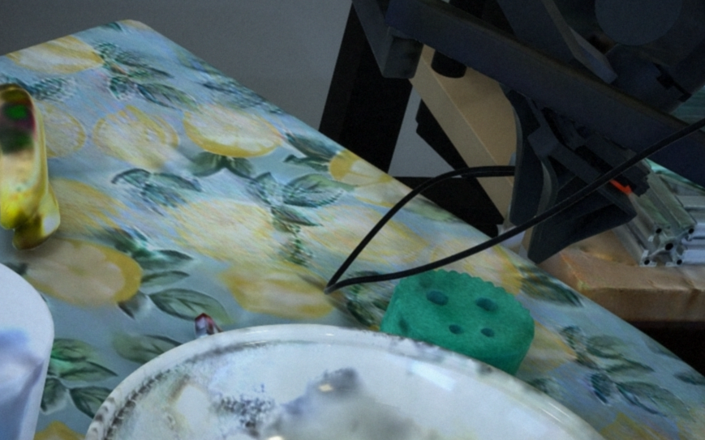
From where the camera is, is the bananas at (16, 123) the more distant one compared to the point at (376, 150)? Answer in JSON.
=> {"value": false}
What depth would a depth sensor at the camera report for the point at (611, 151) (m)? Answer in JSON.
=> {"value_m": 1.30}
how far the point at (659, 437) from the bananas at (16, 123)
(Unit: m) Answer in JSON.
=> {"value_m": 0.47}
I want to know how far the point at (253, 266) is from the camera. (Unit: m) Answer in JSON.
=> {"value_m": 1.40}
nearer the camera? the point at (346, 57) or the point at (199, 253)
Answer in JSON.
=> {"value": "point at (199, 253)"}
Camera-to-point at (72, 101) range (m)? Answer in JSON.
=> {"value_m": 1.53}
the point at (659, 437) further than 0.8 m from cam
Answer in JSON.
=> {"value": true}
